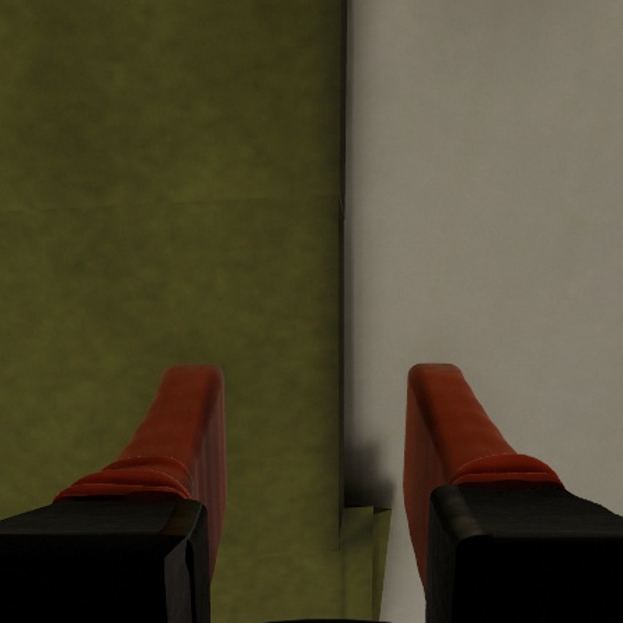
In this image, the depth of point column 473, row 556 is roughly 0.124 m.
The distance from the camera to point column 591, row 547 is 0.121 m.
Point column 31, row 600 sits 0.120 m from the camera.
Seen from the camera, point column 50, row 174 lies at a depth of 0.206 m.
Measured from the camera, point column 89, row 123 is 0.202 m away.
